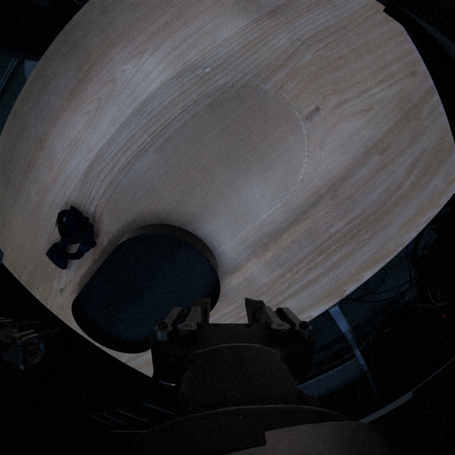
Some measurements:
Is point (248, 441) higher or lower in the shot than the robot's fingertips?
Lower
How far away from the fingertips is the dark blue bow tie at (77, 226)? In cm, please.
21.8
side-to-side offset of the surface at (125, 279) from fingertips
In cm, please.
left: 14.9
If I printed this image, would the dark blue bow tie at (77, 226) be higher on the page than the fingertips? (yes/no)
Yes
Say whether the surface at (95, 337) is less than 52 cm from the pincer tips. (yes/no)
Yes
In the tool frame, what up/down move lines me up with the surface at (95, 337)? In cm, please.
down: 13.3
